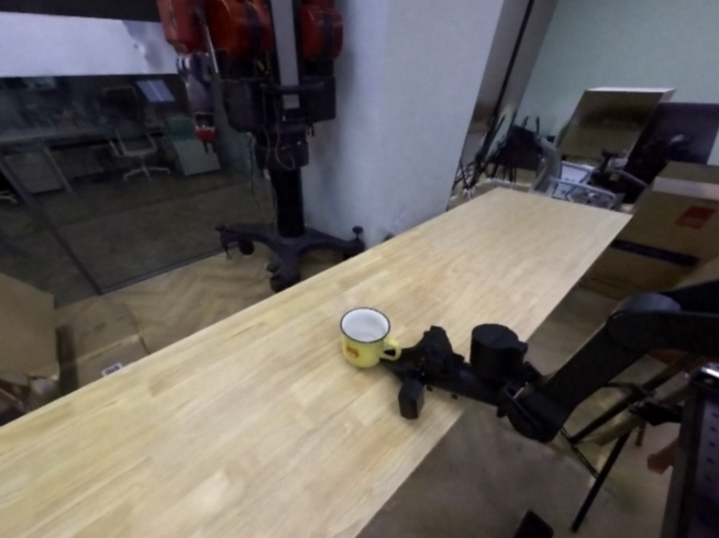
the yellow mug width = 3.7 inches
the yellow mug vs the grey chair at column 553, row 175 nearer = the yellow mug
